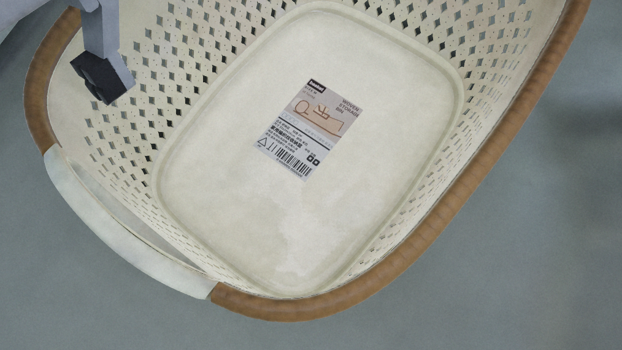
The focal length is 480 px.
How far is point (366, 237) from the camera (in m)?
0.359
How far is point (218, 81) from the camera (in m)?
0.416
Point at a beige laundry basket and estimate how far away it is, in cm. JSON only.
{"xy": [270, 171], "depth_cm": 38.0}
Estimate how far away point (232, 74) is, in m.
0.422
